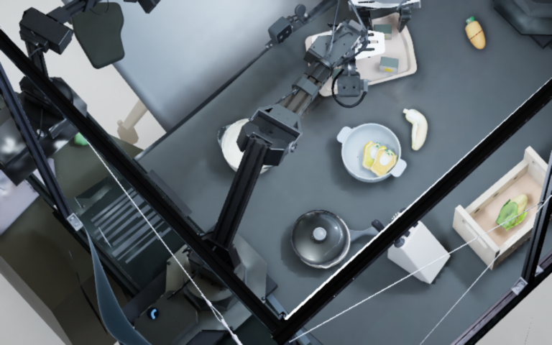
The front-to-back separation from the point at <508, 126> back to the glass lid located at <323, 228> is 4 feet.
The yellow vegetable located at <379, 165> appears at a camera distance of 14 feet.
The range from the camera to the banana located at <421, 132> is 14 feet.
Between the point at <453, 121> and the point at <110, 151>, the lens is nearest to the point at <110, 151>.
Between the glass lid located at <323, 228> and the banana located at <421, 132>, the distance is 1 foot.
